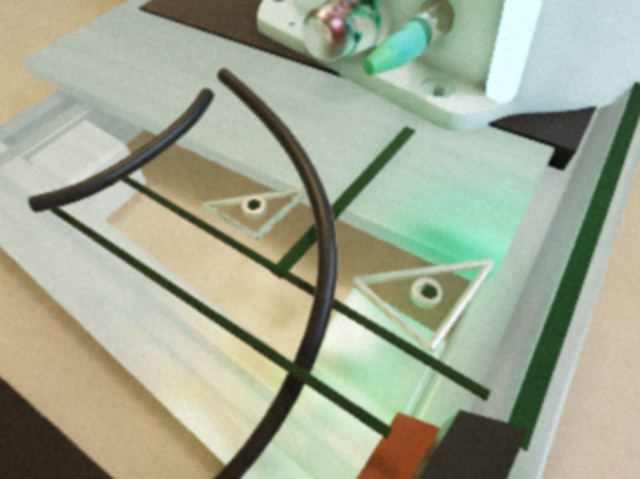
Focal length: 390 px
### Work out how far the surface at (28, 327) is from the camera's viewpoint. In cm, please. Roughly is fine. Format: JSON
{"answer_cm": 18}

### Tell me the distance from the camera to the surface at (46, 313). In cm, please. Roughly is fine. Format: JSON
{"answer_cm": 19}

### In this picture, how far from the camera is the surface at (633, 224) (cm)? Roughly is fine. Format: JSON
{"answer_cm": 21}

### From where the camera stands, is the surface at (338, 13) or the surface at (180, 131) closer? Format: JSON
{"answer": "surface at (180, 131)"}

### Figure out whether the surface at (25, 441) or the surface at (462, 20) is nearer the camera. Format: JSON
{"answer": "surface at (25, 441)"}

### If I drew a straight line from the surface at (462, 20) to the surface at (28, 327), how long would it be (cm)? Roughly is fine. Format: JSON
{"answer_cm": 25}

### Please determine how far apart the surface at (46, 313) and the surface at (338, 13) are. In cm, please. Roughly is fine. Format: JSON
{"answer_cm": 20}

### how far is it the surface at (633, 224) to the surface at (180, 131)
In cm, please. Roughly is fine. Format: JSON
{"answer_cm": 22}

